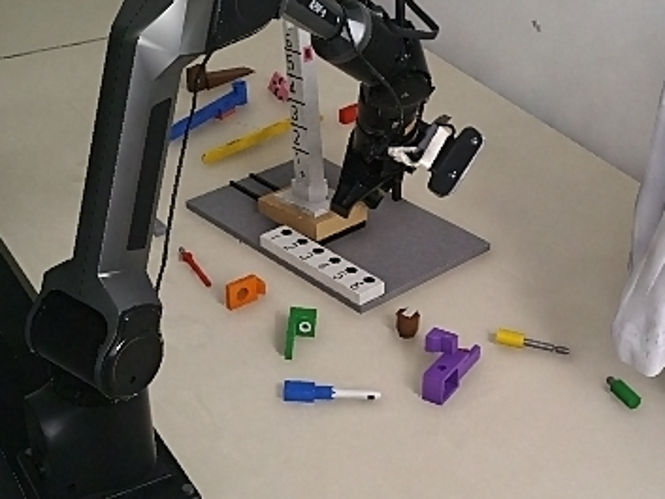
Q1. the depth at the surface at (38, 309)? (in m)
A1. About 1.03 meters

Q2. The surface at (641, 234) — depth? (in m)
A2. About 1.17 meters

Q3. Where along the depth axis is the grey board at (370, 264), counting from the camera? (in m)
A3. About 1.40 meters

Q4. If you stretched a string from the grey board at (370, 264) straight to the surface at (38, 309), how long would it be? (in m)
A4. About 0.46 meters

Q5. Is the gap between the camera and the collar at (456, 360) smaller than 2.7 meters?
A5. Yes

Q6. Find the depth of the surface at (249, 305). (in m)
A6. About 1.35 meters

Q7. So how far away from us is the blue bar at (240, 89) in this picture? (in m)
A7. About 1.75 meters

